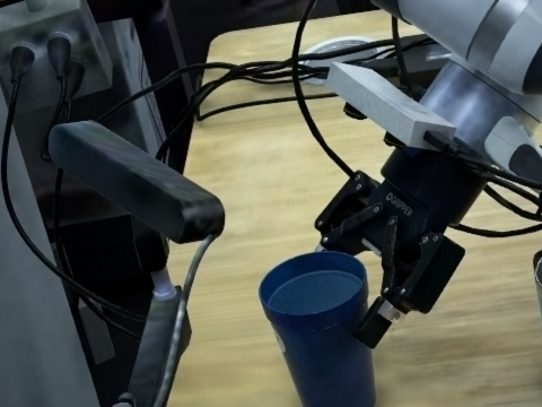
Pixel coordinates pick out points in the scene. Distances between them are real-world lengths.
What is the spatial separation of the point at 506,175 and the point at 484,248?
322mm

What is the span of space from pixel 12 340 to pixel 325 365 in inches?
41.60

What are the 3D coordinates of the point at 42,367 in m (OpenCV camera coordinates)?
(-0.280, 0.201, 2.968)

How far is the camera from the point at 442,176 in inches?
72.32

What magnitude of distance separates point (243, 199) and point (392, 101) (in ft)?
1.460

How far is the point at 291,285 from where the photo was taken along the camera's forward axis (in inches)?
75.01

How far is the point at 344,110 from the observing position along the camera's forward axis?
6.074ft

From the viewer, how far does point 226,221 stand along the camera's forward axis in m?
2.193

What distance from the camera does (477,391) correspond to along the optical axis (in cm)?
190.3

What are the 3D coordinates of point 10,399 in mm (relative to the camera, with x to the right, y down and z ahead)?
(-303, 228, 2820)

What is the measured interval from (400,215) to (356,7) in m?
1.274

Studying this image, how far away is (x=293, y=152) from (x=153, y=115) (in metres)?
1.583

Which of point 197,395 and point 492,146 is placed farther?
point 197,395

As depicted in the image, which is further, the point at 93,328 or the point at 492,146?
the point at 93,328

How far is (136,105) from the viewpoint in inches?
145.54

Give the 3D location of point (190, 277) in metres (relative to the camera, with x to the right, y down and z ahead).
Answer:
(-0.052, 0.048, 1.563)

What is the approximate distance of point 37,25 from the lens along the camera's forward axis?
107.10 inches

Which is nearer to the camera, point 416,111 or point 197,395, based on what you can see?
point 416,111

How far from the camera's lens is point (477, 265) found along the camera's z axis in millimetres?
2050

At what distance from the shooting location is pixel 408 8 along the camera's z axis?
1.772m

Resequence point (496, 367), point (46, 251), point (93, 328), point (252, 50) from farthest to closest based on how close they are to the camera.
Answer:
point (93, 328)
point (46, 251)
point (252, 50)
point (496, 367)

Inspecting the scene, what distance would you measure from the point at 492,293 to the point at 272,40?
1.795 feet

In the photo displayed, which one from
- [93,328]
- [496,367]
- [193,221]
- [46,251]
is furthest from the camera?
[93,328]
